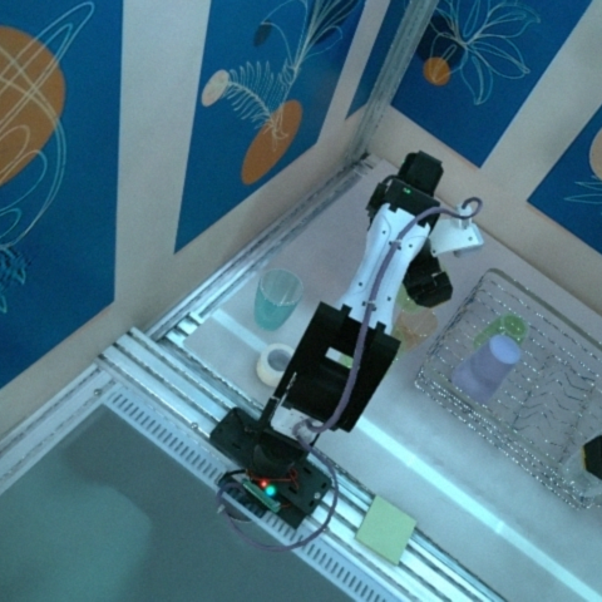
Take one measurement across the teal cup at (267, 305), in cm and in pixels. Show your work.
True size ≈ 6.7 cm
Edges: (254, 300), (290, 315)
Apparent size = sqrt((290 - 254)^2 + (315 - 300)^2) = 39 px
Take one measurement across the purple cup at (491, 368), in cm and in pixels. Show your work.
True size ≈ 7.3 cm
Edges: (471, 353), (505, 379)
Apparent size = sqrt((505 - 471)^2 + (379 - 353)^2) = 43 px
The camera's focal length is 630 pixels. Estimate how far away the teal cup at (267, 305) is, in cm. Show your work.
Depth = focal length * true size / apparent size = 630 * 6.7 / 39 = 108.2 cm
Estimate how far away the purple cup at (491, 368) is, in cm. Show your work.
Depth = focal length * true size / apparent size = 630 * 7.3 / 43 = 107.0 cm
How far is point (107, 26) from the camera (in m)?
0.553
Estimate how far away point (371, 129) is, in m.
1.441
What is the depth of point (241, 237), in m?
1.225
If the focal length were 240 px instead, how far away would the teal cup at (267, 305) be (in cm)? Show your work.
Depth = focal length * true size / apparent size = 240 * 6.7 / 39 = 41.2 cm
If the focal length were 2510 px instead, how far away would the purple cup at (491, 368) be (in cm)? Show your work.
Depth = focal length * true size / apparent size = 2510 * 7.3 / 43 = 426.1 cm
